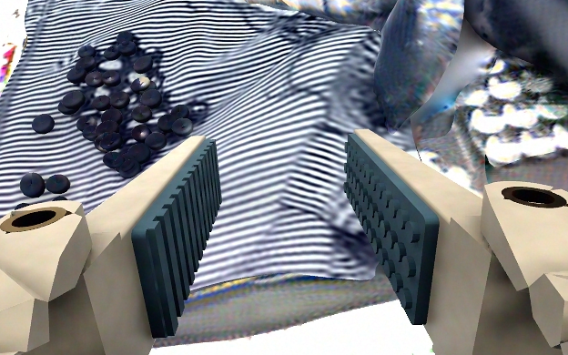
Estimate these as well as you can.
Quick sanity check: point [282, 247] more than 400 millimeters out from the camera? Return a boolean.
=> False
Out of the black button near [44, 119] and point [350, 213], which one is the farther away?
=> I'd go with the black button near [44, 119].
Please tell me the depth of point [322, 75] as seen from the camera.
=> I'd estimate 235 millimeters.
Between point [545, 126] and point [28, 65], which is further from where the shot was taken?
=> It's point [28, 65].
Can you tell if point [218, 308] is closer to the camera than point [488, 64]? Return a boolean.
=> True
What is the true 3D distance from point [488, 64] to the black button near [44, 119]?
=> Around 344 millimeters, point to point.
